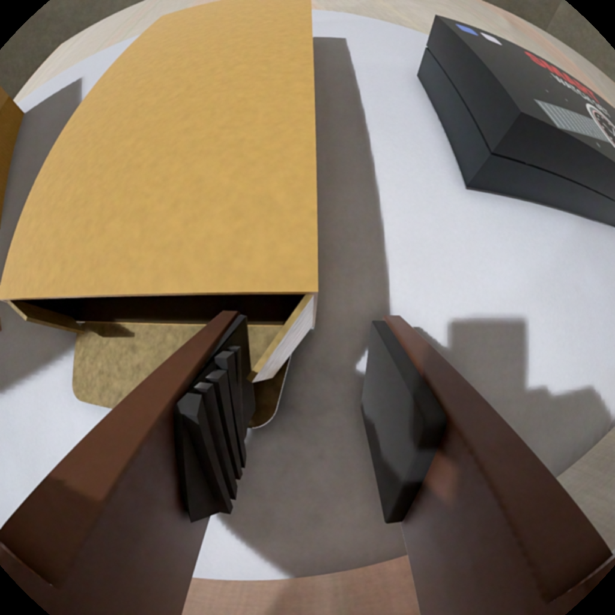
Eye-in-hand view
Laterally, the spot at <122, 87> lies away from the gripper tips by 2.9 inches left.
The black smartwatch box near <528, 123> is located 4.1 inches from the end effector's fingertips.
With respect to the gripper tips, the lateral displacement of the spot at <451, 121> is 2.5 inches right.
